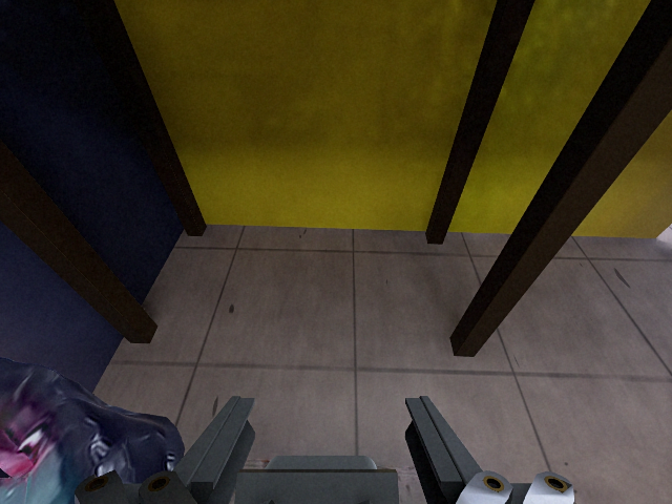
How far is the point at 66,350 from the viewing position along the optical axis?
0.728 metres

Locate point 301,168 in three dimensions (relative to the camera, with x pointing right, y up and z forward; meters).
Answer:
(-0.119, 0.291, 1.058)

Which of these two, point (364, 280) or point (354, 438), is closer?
point (354, 438)

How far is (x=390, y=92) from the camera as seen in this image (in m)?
0.866

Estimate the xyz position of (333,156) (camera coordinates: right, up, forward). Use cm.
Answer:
(-0.9, 32.0, 102.0)

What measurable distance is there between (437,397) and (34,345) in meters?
0.950

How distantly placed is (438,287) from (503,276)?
0.434 m

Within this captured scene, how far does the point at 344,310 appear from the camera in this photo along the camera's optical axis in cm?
99.0

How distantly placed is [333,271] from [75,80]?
2.846 feet

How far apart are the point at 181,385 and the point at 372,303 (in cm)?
60.3

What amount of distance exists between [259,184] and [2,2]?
2.235 feet

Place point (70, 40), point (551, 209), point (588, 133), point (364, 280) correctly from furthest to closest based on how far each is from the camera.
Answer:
point (364, 280) → point (70, 40) → point (551, 209) → point (588, 133)

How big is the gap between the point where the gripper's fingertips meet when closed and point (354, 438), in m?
0.681

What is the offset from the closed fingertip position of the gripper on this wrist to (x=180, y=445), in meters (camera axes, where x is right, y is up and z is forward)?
(-0.169, -0.128, 0.162)

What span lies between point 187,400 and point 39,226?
20.60 inches

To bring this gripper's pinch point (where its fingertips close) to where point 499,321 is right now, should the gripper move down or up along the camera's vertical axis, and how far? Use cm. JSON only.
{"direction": "down", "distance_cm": 8.4}

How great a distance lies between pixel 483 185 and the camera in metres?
1.079

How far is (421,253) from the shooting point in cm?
116.4

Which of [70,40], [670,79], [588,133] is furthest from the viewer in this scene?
[70,40]

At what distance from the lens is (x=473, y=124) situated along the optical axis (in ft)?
2.779

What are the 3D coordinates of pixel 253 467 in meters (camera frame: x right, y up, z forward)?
(-0.191, -0.499, 0.700)

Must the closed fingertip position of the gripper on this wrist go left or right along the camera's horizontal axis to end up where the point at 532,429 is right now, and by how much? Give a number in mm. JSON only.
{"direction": "right", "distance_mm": 496}

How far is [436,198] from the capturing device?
1104 millimetres

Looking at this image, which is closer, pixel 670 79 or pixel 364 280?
pixel 670 79

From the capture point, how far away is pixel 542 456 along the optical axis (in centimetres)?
72.0

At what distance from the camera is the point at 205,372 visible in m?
0.849

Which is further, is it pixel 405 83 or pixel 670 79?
pixel 405 83
